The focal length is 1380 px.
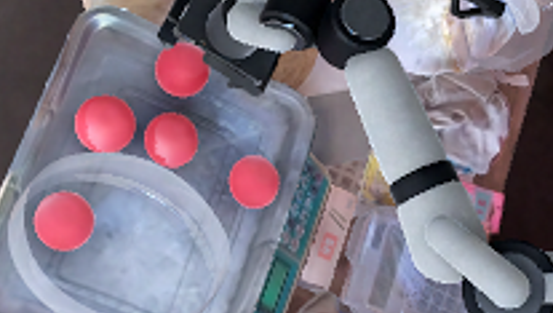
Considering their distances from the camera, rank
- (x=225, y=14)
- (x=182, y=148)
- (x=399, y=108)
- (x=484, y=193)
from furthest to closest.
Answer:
(x=484, y=193)
(x=182, y=148)
(x=225, y=14)
(x=399, y=108)

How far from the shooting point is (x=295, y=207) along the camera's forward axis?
161.0cm

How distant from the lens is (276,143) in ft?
5.168

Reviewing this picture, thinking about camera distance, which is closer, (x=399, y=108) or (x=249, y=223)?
(x=399, y=108)

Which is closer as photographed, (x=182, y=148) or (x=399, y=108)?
(x=399, y=108)

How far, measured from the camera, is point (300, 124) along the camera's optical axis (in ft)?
5.182

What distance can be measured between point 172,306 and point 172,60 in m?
0.264

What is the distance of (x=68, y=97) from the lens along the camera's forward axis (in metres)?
1.512

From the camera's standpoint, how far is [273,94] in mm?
1579

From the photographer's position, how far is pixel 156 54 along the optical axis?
5.121 ft

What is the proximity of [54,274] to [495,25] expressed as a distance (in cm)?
66.6

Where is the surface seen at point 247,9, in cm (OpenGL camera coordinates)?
(-2.8, 14.0, -133.1)

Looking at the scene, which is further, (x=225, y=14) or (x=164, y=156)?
(x=164, y=156)

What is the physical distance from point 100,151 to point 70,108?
2.67 inches

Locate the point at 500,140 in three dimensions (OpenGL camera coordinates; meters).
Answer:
(0.288, 0.021, -1.764)

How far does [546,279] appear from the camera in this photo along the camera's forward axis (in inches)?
47.19

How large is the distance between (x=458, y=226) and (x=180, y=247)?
39.0 cm

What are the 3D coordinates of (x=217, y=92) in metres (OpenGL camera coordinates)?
(-0.066, 0.072, -1.572)

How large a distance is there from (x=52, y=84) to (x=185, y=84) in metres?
0.141

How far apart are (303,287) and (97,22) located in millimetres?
390

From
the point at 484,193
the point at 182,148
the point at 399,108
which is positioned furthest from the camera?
the point at 484,193

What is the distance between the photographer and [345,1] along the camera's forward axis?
1.274m

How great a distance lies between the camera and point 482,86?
176.0cm
